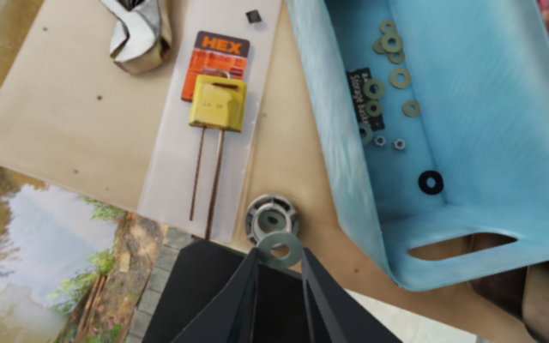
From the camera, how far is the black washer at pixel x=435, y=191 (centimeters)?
~16.5 cm.
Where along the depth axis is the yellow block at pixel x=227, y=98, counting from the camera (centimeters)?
~15.4 cm.
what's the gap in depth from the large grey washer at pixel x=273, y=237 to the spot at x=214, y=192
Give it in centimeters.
~6.4 cm.
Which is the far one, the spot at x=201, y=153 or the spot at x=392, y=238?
The spot at x=201, y=153.
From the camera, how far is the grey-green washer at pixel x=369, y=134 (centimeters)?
~16.9 cm.
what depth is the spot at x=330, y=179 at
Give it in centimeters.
~15.7 cm.
